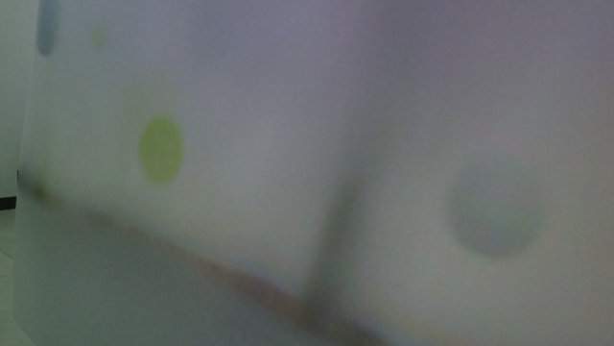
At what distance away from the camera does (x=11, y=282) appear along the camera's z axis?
1343mm

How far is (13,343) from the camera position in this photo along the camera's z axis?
1.036 metres

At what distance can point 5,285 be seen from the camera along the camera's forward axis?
131.3cm

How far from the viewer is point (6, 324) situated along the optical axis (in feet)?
3.645

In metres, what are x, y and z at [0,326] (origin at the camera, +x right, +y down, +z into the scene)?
(-1.040, 0.519, 1.099)

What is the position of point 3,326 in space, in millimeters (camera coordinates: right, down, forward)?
(-1033, 520, 1101)

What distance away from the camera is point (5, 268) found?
1.430 meters

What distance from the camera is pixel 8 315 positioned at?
1152mm

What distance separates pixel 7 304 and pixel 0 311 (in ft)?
0.159

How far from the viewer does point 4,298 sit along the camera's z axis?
1.238 meters

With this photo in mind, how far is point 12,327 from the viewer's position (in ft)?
3.619

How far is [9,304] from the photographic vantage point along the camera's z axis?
1.211m

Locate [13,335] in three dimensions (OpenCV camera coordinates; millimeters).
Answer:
(-966, 536, 1067)
